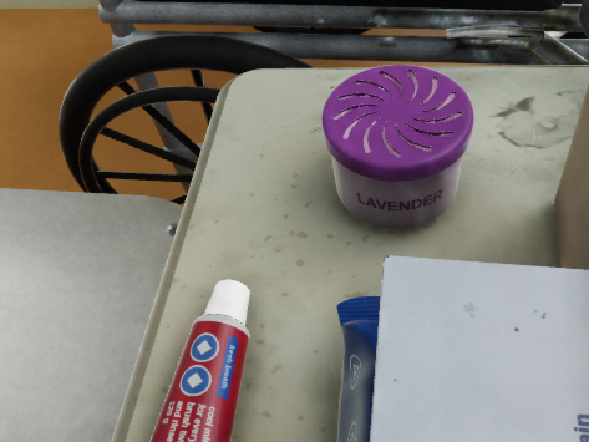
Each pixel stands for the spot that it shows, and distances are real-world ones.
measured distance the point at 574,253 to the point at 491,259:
3.6 centimetres.
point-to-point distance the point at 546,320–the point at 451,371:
2.6 centimetres.
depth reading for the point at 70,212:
49.6 centimetres.
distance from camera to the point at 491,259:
25.2 centimetres.
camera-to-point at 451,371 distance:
13.5 centimetres.
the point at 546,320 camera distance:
14.0 centimetres.
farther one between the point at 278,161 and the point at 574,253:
The point at 278,161.
